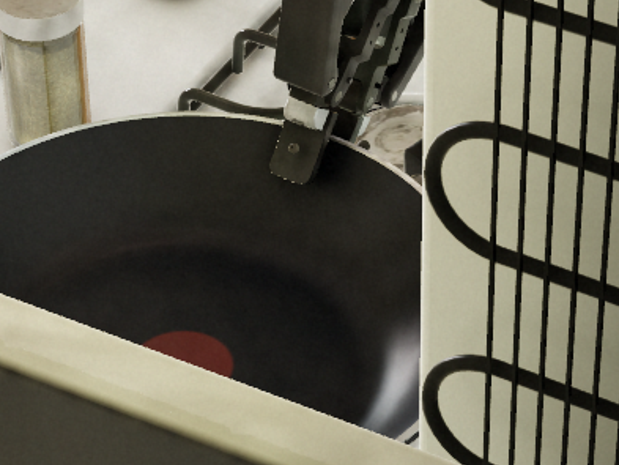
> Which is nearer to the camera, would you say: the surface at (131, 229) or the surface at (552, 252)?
surface at (552, 252)
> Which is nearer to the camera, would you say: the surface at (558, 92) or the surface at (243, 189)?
surface at (558, 92)
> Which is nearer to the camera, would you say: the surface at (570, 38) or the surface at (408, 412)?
surface at (570, 38)
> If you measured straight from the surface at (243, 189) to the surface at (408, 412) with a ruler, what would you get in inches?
6.8
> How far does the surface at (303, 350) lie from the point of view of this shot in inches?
49.2
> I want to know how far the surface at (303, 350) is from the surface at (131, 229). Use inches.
4.5
